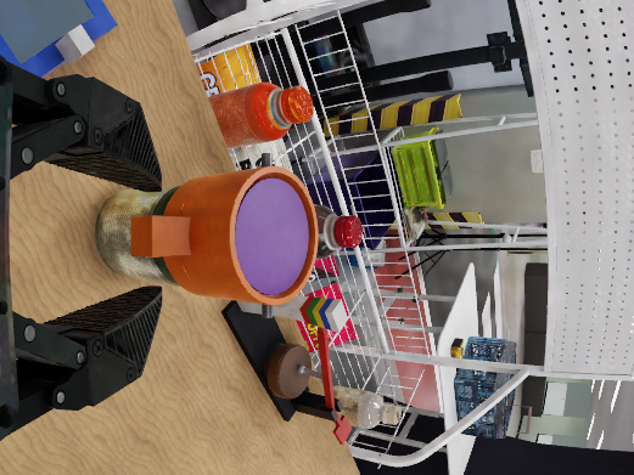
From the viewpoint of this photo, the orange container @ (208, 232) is 20.1 centimetres away.
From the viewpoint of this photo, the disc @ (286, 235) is 23.3 centimetres away.
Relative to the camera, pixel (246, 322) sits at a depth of 41.3 centimetres.
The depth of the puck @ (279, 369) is 41.3 centimetres.
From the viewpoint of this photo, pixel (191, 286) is 22.8 centimetres away.
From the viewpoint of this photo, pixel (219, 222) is 19.8 centimetres away.
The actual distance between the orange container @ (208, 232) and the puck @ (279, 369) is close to 25.2 centimetres.
